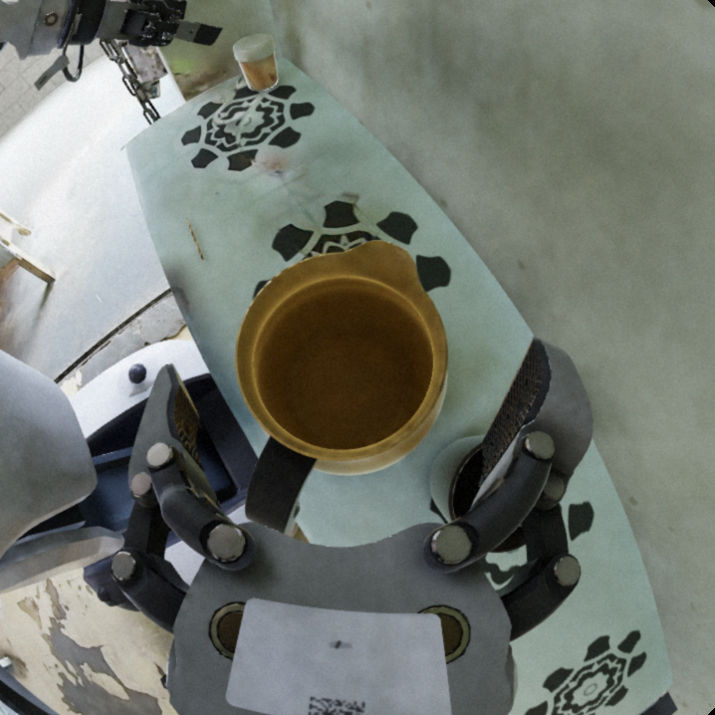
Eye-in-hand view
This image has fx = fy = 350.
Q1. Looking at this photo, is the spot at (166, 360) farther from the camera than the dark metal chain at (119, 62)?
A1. Yep

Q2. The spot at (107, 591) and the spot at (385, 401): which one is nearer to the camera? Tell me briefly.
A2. It's the spot at (385, 401).

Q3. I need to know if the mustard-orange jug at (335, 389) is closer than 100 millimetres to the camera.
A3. Nope

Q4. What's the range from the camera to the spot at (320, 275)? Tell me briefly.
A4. Estimated at 175 millimetres.

